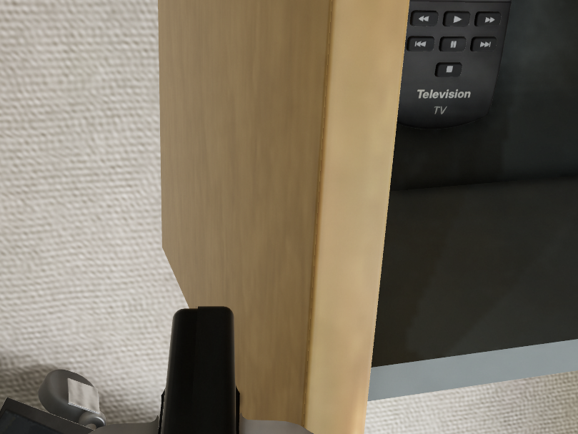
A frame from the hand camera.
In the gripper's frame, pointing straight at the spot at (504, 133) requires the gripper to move down.
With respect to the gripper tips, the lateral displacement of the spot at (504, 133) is 5.3 inches right.
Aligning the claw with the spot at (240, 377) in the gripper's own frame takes 0.3 inches right and 2.9 inches down.
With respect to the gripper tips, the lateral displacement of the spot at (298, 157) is 0.8 inches right.
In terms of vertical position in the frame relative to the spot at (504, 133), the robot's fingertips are further down.
